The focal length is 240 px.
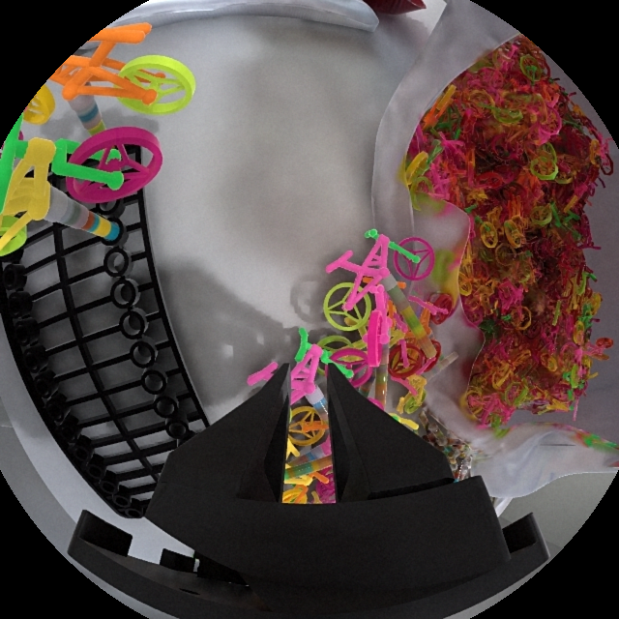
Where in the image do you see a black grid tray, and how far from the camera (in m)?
(130, 505), 0.088 m

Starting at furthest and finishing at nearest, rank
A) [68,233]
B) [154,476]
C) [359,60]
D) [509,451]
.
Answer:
[509,451]
[359,60]
[154,476]
[68,233]

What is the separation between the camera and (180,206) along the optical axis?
0.331 ft

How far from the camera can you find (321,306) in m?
0.15

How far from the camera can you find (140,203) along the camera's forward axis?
0.09 meters

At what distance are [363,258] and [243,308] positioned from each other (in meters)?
0.09

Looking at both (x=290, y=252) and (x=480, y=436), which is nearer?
(x=290, y=252)

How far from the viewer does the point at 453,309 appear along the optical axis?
0.20m

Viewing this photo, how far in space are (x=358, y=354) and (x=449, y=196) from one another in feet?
0.50

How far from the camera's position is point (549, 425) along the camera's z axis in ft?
0.51

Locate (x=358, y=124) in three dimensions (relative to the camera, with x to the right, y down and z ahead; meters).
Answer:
(0.037, -0.139, 0.141)

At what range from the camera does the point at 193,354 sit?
0.12 metres

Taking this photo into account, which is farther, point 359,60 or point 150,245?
point 359,60

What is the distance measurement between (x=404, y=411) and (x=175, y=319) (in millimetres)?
210

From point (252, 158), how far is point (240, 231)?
4.4 centimetres

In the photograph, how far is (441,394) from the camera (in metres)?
0.23

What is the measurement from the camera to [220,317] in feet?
0.39

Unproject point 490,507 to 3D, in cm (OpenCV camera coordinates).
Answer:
(3.5, 3.8, 2.5)
